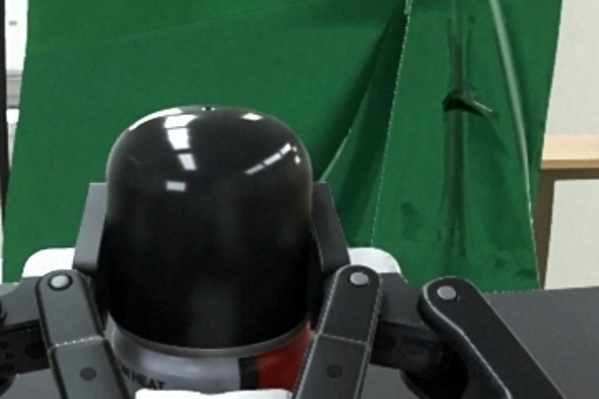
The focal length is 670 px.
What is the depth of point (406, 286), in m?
0.142
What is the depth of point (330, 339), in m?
0.118
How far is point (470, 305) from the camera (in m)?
0.129
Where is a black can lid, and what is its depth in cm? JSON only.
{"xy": [207, 276], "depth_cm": 14.3}
